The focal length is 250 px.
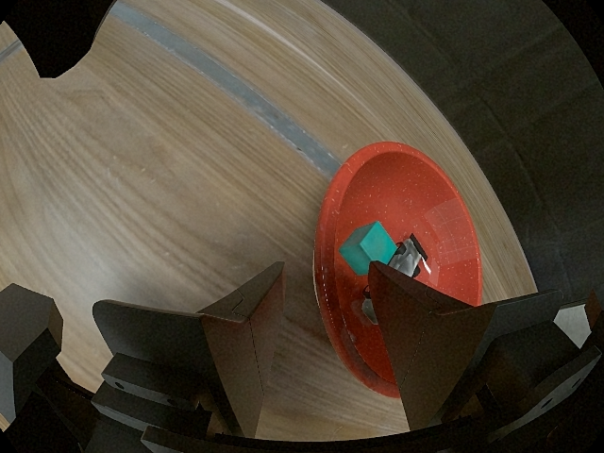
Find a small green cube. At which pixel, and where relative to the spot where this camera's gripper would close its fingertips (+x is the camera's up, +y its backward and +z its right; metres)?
(366, 240), offset (0.012, -0.041, 0.029)

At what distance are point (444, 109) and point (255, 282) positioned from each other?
1.365 feet

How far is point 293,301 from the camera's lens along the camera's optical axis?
15.1 centimetres

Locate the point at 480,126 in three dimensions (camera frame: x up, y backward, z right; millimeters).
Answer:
(165, -319, 297)

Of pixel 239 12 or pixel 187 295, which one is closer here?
pixel 187 295

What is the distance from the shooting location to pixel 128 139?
125 millimetres

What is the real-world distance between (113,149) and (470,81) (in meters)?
0.432

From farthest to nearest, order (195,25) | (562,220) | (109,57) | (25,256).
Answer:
(562,220), (195,25), (109,57), (25,256)

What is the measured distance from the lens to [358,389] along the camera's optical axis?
0.156m

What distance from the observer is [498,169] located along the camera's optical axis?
352mm

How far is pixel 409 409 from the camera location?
62 mm

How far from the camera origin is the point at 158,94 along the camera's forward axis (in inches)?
5.47

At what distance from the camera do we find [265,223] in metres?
0.156

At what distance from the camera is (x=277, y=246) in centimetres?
15.6

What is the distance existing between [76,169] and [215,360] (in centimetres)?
14.9

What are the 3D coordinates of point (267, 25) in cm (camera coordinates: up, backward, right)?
(21.3, -20.5, -3.7)

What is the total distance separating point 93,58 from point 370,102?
0.886 feet
